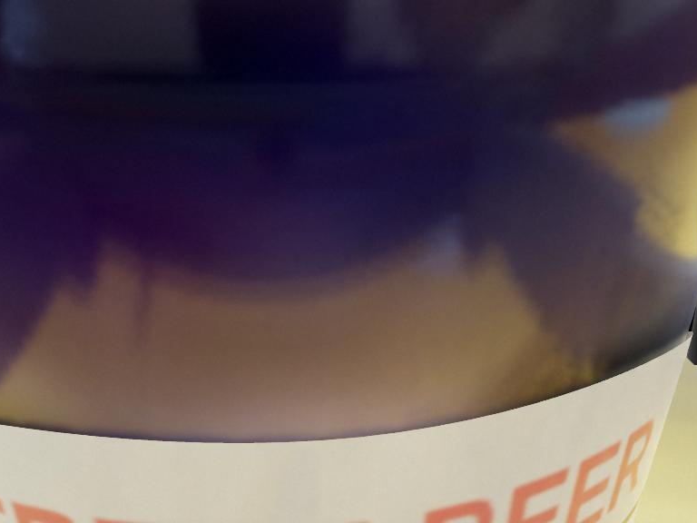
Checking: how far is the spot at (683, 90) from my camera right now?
33 mm, roughly.
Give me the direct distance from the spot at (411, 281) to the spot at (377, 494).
Somewhere around 13 mm.
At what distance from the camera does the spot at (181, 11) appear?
26 mm.
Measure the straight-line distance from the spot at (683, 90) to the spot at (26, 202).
Estimated: 30 mm.
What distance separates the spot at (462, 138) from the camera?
It's 29 mm away.
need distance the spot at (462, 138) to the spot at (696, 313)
Roughly 67 mm.
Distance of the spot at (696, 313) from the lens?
Approximately 84 mm.
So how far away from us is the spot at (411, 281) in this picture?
Maybe 32 mm.
